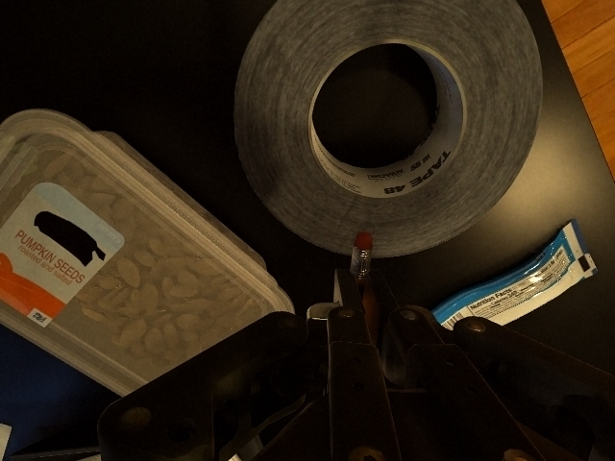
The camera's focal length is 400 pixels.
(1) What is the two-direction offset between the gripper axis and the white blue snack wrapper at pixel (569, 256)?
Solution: right 169 mm / down 29 mm
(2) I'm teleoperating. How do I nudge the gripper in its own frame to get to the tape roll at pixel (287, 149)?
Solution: left 30 mm / up 52 mm / forward 61 mm
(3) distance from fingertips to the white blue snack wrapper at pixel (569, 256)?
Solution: 207 mm
